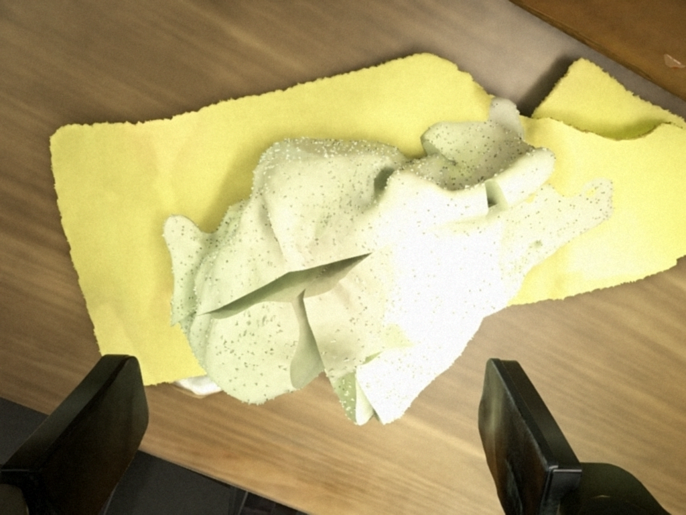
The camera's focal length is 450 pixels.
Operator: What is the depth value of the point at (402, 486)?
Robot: approx. 33.8 cm
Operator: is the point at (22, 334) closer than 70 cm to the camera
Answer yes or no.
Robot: yes
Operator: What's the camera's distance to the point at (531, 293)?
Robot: approx. 28.3 cm
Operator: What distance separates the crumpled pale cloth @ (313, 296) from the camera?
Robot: approx. 17.7 cm
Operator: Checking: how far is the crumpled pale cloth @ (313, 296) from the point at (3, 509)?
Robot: approx. 11.7 cm
